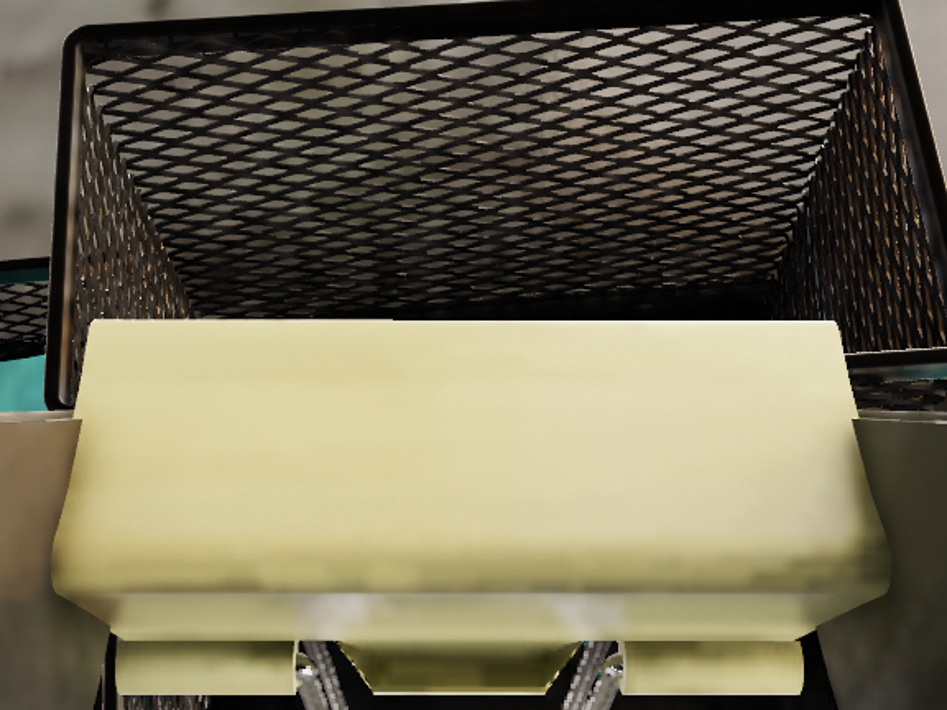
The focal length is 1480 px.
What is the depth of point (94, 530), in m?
0.085
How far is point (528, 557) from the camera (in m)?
0.084
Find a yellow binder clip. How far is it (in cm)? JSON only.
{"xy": [584, 442], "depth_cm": 9.0}
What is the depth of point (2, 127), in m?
0.291
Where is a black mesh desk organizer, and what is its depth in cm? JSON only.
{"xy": [836, 244], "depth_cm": 21.3}
